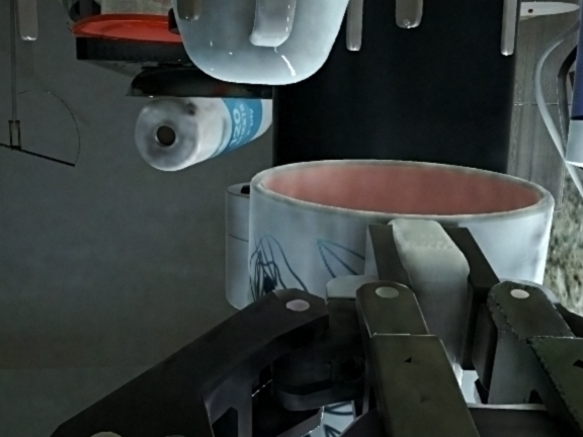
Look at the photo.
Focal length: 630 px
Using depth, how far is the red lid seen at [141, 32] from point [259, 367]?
20.9 inches

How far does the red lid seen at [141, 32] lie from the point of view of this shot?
22.9 inches

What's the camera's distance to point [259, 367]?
4.2 inches

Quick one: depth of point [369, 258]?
6.3 inches

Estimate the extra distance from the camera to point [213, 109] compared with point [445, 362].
38.6 inches

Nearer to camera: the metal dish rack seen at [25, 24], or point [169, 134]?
the metal dish rack seen at [25, 24]

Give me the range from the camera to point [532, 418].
3.8 inches

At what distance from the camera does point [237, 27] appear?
10.2 inches

